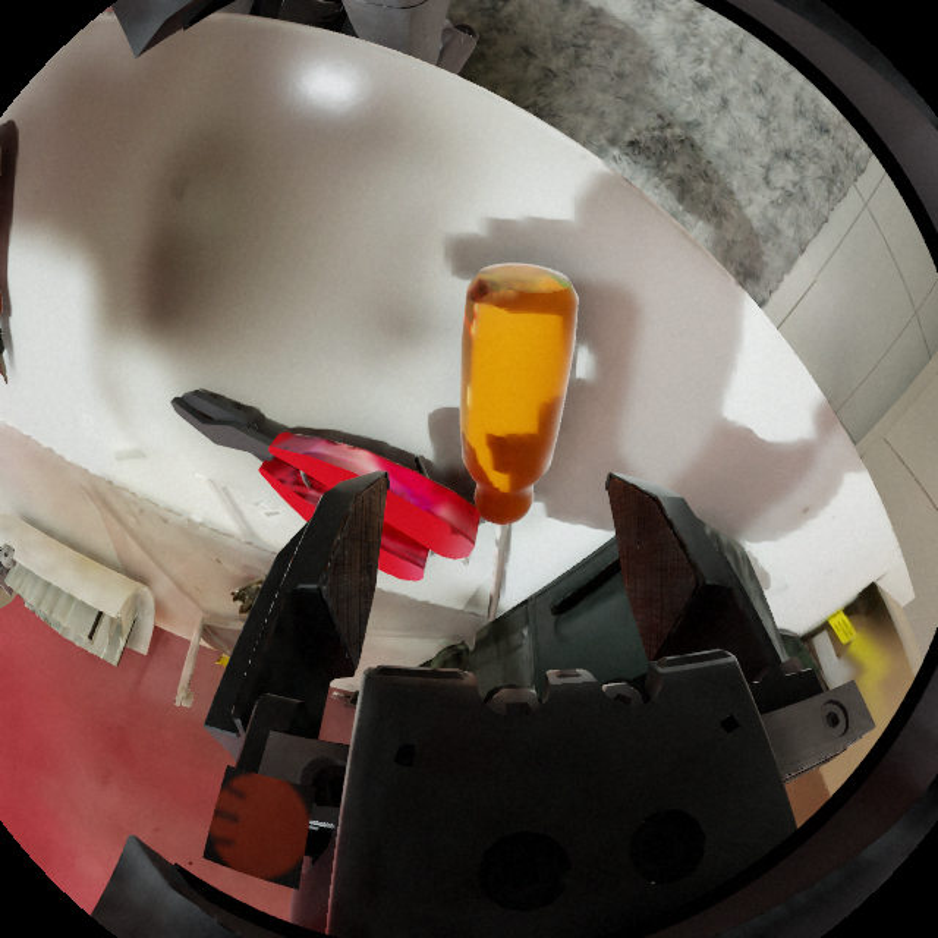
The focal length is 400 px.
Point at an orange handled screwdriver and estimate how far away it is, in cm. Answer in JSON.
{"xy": [510, 326], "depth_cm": 8.3}
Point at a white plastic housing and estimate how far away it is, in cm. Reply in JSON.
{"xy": [125, 613], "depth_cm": 23.4}
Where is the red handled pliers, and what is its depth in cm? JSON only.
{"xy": [422, 531], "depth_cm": 14.3}
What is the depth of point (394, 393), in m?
0.130
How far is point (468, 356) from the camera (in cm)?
9.6
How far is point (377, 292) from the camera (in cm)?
10.6
